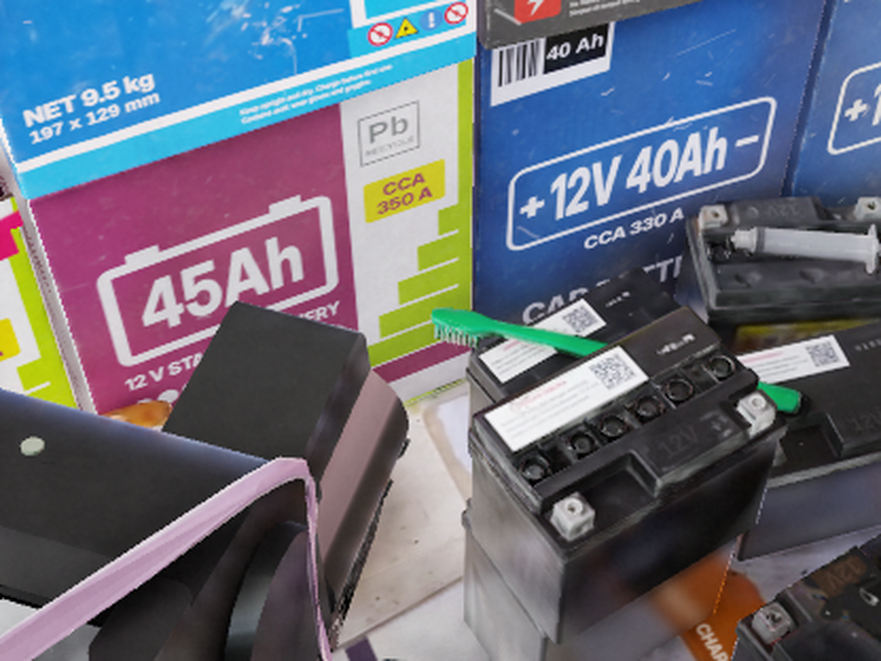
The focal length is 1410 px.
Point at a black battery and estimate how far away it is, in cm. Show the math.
Position in the image: (619, 458)
Edges: (485, 549), (760, 380)
Size in the image = √((760 − 485)² + (549 − 380)²) = 323 px
Real size ≈ 13.7 cm
Depth = focal length × real size / size in the image = 1410 × 13.7 / 323 = 59.8 cm
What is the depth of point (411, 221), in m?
0.697
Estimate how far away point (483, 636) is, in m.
0.700
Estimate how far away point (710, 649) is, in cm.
71.5
